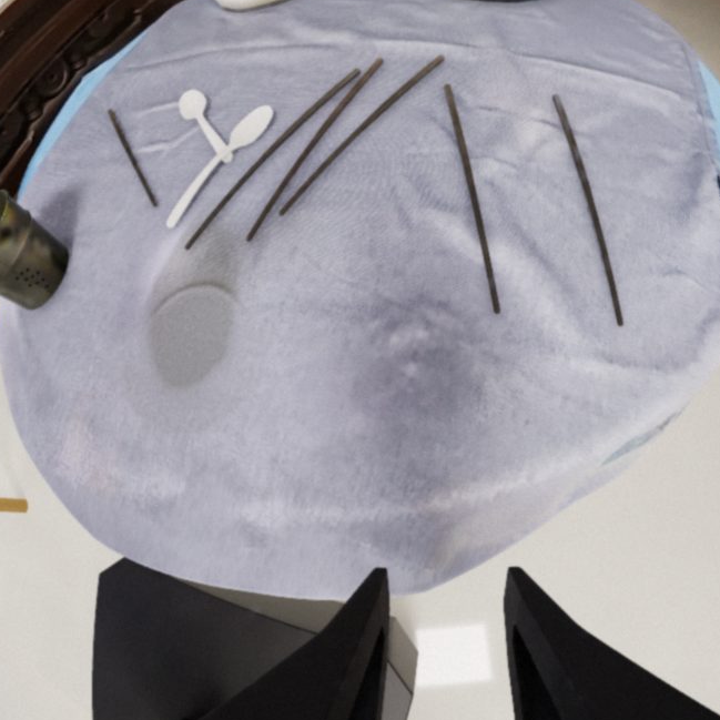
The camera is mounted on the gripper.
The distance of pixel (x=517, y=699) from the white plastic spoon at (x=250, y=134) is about 45.2 centimeters.
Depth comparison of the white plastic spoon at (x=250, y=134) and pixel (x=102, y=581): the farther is pixel (x=102, y=581).
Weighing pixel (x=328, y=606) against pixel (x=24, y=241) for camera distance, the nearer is pixel (x=24, y=241).
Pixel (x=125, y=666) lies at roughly 60.2 centimeters from the camera.
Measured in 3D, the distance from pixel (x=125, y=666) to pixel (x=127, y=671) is 1.1 centimeters.
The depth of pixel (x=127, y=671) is 59.8 centimeters.
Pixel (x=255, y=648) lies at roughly 58.1 centimeters from the camera.
